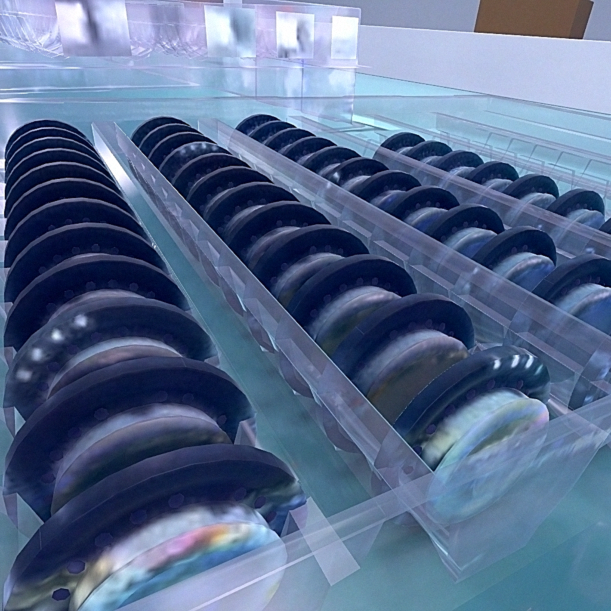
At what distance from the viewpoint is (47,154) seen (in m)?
0.172

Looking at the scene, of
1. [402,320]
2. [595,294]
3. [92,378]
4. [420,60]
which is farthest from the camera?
[420,60]

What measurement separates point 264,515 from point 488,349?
0.146 feet

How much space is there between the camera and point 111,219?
5.33 inches

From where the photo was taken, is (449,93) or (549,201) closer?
(549,201)

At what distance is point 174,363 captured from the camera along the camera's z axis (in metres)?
0.073

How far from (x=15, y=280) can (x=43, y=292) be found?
0.070 ft

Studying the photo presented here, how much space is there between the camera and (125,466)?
7.1cm

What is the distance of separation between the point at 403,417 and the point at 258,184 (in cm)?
9.9

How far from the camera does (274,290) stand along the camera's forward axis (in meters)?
0.124

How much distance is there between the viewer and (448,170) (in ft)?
0.702

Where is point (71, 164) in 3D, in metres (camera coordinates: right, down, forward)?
(-0.078, -0.047, 0.160)

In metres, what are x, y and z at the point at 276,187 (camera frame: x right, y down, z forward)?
(-0.009, -0.038, 0.155)

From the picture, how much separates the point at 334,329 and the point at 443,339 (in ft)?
0.079

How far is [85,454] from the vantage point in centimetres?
6.6

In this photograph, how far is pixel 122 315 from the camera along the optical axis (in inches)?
3.37

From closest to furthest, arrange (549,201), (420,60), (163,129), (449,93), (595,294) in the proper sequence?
(595,294) < (549,201) < (163,129) < (449,93) < (420,60)

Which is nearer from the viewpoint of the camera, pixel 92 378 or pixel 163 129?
pixel 92 378

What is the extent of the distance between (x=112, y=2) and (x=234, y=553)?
0.353 meters

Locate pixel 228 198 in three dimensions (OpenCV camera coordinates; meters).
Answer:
(-0.024, -0.033, 0.149)

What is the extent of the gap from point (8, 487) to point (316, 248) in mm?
83

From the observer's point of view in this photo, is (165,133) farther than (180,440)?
Yes

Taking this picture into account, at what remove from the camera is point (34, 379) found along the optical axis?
0.084 m
